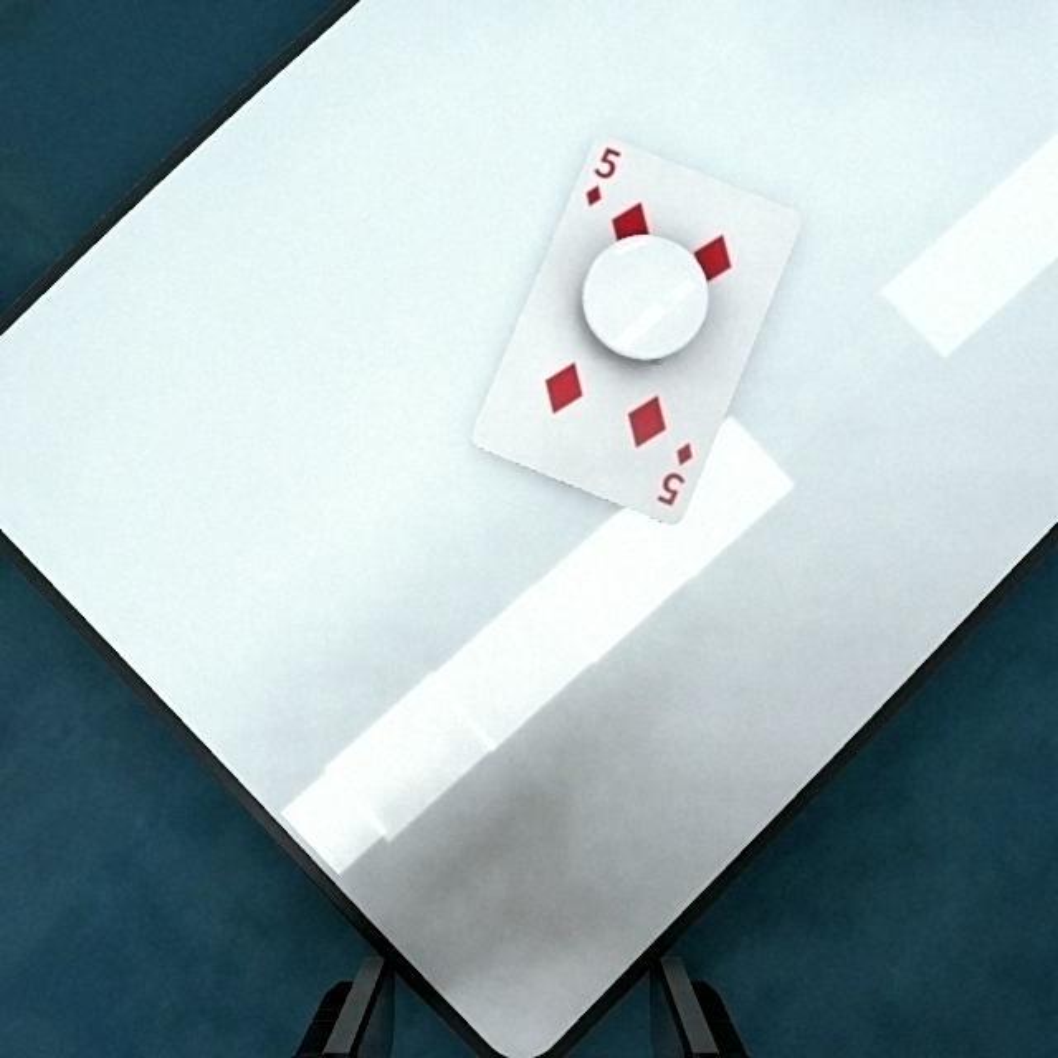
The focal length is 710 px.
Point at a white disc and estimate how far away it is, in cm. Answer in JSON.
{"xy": [662, 291], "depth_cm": 16.5}
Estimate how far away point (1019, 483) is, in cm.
17.6
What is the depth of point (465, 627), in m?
0.174
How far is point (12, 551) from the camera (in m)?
0.175
